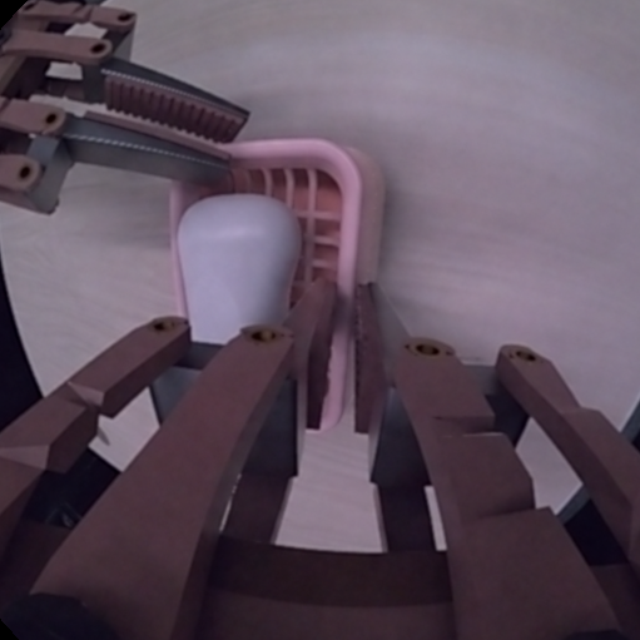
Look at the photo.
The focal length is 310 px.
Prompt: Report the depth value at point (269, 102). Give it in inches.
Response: roughly 5.1 in

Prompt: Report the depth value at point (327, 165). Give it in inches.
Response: roughly 3.8 in

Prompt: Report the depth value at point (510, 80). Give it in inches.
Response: roughly 3.5 in

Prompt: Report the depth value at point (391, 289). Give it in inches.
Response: roughly 5.7 in

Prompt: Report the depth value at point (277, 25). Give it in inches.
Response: roughly 4.3 in

